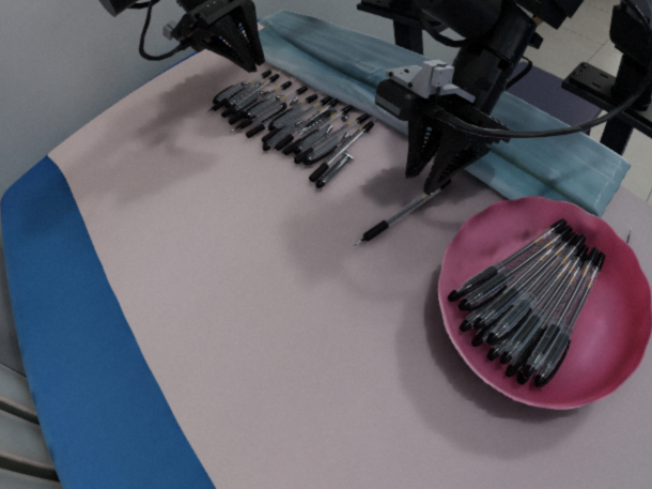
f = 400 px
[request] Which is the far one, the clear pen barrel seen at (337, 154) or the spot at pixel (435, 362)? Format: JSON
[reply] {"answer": "clear pen barrel seen at (337, 154)"}
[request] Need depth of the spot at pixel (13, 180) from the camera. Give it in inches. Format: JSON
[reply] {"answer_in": 26.0}
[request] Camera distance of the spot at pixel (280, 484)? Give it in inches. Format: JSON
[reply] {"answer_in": 11.8}
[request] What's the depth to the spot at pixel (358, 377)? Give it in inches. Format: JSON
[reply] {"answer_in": 13.6}
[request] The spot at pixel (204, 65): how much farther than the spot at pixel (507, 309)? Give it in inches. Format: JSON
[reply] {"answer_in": 16.0}
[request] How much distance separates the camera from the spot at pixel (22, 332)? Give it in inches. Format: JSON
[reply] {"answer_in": 16.9}
